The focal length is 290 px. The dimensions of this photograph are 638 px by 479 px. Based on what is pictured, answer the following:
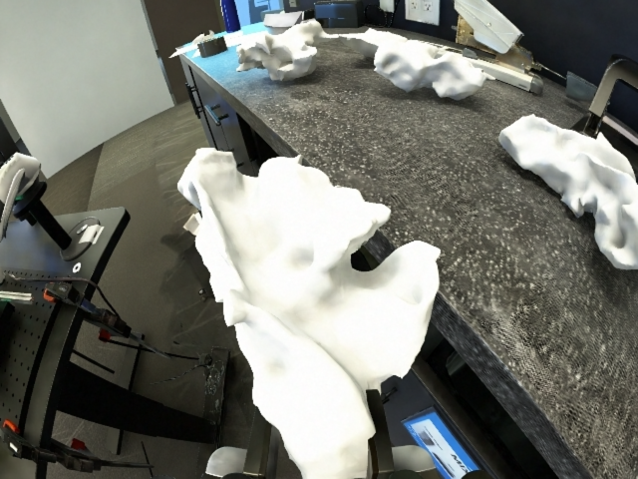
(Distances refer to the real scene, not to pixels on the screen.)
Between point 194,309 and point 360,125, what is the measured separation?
1.107 metres

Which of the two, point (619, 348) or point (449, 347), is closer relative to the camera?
point (619, 348)

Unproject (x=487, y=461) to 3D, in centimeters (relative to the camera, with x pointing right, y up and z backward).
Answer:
(17.9, -23.5, -20.2)

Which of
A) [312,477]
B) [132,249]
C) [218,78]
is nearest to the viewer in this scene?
[312,477]

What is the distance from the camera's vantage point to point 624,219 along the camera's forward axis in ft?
0.352

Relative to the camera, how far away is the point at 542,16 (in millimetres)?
348

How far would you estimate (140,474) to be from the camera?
0.662 m

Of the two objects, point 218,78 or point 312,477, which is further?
point 218,78

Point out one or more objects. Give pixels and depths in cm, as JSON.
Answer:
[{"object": "white crumpled paper", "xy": [295, 283], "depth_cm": 11.0}]

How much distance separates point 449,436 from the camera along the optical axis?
25.5 centimetres

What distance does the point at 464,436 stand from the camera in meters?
0.228

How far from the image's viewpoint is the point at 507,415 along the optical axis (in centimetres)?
68.9

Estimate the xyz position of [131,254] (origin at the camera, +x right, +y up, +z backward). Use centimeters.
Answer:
(-107.1, -8.8, -139.3)

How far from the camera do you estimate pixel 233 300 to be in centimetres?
8.1

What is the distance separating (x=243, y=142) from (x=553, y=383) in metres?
0.604

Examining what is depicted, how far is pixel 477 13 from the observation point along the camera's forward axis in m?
0.338

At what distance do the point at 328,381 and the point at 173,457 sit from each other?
1109 millimetres

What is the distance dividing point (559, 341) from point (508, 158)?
18.6 centimetres
